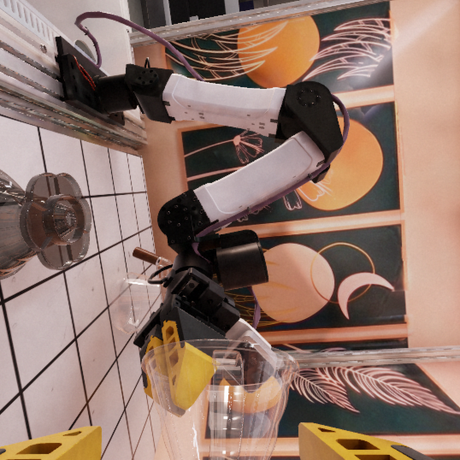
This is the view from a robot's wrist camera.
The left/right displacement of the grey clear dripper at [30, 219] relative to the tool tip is 14.8 centimeters to the left.
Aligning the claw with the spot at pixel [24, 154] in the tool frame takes 22.1 centimeters to the left and 17.7 centimeters up.
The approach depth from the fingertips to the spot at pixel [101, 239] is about 36.9 centimeters.
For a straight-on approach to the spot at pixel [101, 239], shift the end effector 18.9 centimeters to the left and 6.7 centimeters up.
